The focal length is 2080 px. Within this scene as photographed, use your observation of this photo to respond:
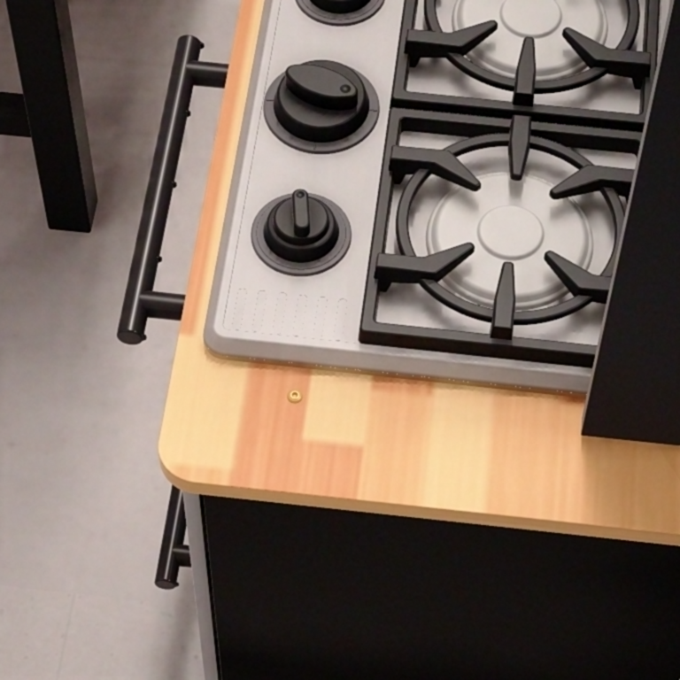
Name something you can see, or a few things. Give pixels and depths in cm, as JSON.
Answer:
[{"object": "oven door", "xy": [154, 217], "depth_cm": 110.0}, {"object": "knob", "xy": [312, 96], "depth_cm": 103.6}]

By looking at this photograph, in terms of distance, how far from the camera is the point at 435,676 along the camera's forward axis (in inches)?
48.13

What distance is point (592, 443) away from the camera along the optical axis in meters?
0.97

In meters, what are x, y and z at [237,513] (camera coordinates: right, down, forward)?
(-0.053, 0.090, 1.076)

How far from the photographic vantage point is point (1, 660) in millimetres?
1476

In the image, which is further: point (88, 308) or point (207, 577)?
point (88, 308)

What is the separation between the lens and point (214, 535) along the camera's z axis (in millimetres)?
1100

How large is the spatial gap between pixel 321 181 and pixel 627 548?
24.3 cm

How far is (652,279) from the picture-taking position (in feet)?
2.81

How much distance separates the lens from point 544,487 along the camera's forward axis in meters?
0.95

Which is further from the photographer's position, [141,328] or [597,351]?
[141,328]

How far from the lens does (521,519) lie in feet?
3.11

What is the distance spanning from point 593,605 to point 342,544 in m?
0.14

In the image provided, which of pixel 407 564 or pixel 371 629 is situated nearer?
pixel 407 564

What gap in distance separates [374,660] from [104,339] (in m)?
0.49

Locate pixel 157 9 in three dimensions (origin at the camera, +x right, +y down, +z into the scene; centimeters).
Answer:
(-15.9, -28.7, 180.3)

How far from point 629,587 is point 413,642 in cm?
14.9

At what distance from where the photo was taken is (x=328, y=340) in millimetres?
981
